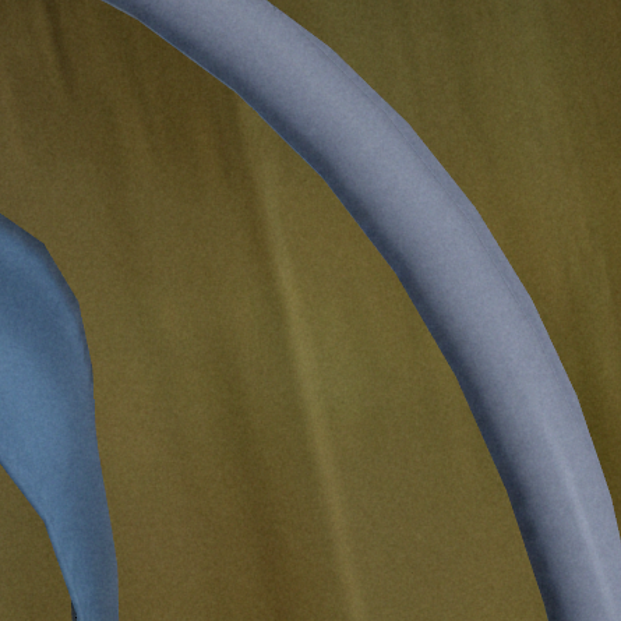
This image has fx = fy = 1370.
[INFO] depth at point (507, 413) (cm): 8
[INFO] distance camera to point (496, 76) (cm): 35
[INFO] true distance point (496, 76) to point (129, 196) (cm): 11
